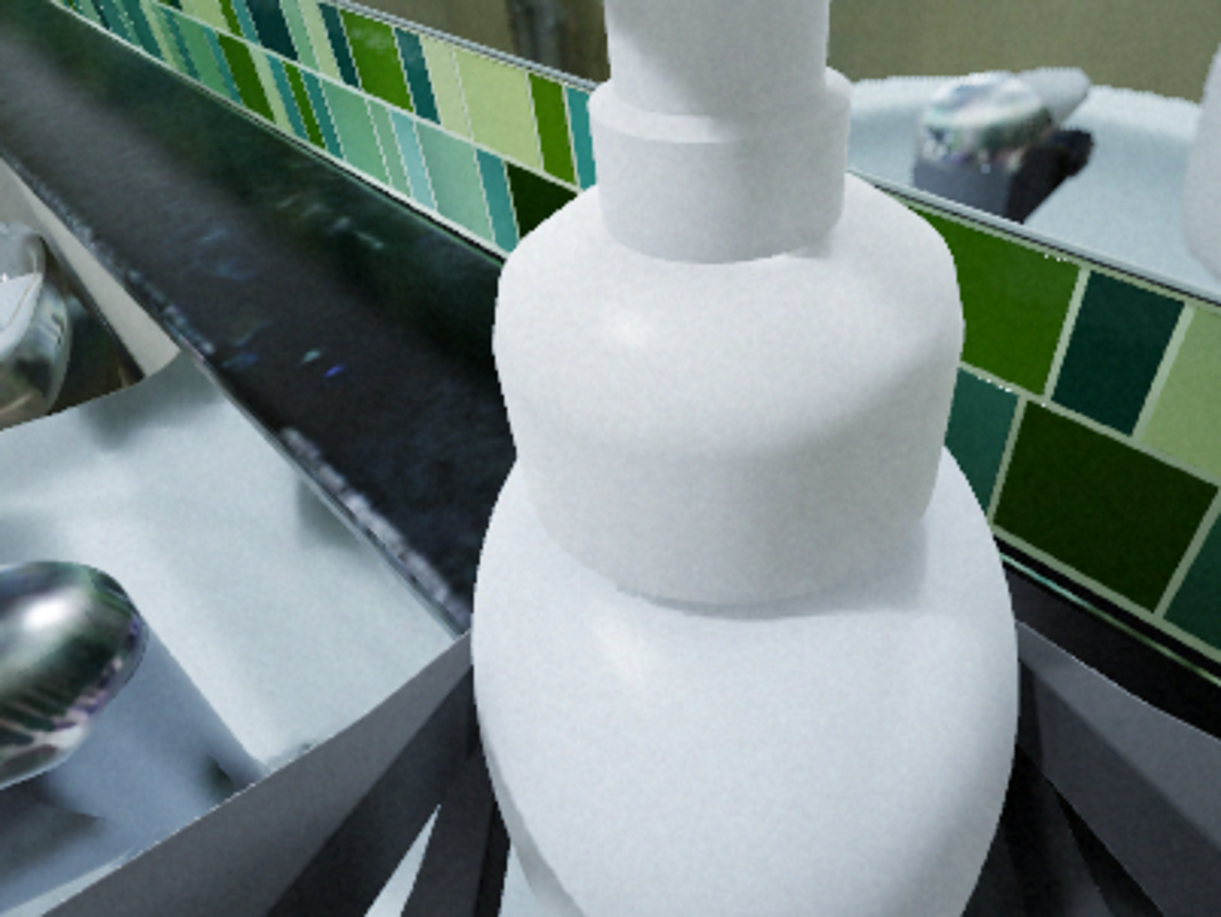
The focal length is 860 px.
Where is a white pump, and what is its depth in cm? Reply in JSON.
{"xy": [736, 332], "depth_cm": 6.1}
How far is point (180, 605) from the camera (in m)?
0.36
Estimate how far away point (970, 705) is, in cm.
7.7
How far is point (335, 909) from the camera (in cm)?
6.4
